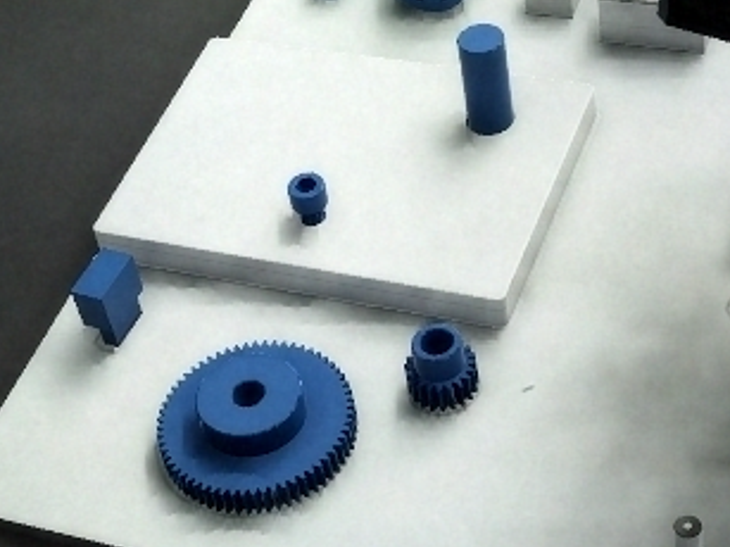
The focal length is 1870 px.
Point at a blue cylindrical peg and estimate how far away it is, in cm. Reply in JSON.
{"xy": [483, 67], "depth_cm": 62.3}
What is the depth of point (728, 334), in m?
0.585
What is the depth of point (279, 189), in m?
0.644
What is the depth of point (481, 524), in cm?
55.3
